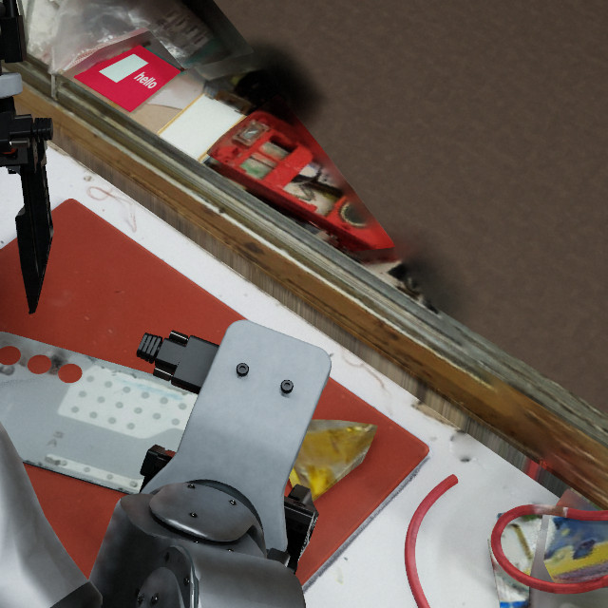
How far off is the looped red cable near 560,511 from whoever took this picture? 86.4 centimetres
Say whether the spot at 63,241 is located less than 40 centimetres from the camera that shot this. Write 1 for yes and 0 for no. 0
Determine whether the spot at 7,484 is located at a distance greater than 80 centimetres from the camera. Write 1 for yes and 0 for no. 0
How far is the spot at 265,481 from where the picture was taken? 72.5 centimetres
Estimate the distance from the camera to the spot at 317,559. 86.2 centimetres
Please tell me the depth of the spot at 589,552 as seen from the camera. 85.5 centimetres
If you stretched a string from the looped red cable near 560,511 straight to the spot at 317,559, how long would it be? 12.3 centimetres
